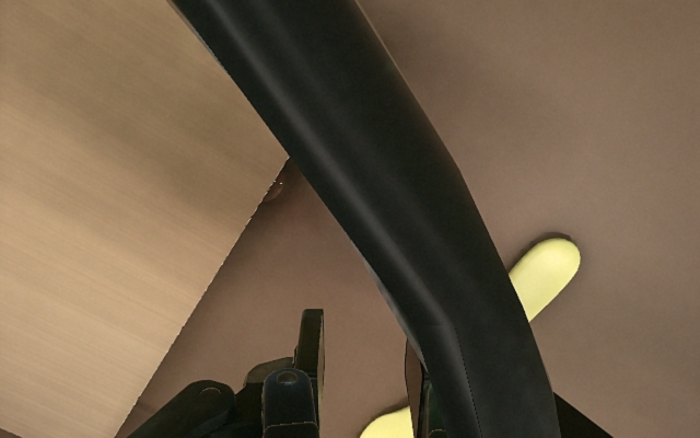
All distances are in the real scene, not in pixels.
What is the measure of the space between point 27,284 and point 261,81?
26.3 centimetres

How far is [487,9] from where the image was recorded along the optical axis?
0.212 meters

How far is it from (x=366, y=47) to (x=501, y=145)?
0.218m

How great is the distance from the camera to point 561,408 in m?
0.142

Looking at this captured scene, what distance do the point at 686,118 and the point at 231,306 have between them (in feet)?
0.650

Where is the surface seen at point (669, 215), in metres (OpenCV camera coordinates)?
(0.129, -0.002, 0.245)

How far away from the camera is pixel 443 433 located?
0.419ft

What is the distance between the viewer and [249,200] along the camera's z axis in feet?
0.758

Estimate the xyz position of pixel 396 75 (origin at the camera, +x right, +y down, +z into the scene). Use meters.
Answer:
(0.002, -0.006, 0.026)

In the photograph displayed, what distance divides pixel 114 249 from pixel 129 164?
0.037m

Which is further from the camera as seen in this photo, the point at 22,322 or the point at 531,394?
the point at 22,322

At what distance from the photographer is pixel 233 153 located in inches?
8.78

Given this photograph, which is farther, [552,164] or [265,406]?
[552,164]

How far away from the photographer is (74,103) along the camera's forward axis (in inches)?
8.49

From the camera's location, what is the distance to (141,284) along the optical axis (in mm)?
248

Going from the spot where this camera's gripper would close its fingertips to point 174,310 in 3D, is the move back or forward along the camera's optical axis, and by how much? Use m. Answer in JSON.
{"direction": "forward", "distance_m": 0.057}

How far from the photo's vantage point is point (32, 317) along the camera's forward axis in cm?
25.6

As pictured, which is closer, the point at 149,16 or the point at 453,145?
the point at 149,16

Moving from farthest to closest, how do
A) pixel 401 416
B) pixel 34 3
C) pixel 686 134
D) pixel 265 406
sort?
pixel 401 416 → pixel 686 134 → pixel 34 3 → pixel 265 406

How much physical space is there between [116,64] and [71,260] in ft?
0.274

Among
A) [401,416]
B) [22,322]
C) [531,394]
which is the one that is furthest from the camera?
[401,416]

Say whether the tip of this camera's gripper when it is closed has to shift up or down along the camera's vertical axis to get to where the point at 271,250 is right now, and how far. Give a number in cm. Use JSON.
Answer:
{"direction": "up", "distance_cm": 2.4}

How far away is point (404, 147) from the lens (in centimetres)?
2.5

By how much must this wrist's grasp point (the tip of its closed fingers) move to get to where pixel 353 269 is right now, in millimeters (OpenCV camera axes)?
(-2, -15, 63)

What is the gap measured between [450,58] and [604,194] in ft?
0.275

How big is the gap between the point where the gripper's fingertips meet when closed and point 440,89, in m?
0.095

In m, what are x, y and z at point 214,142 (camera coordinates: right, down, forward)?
(-0.049, -0.028, 0.221)
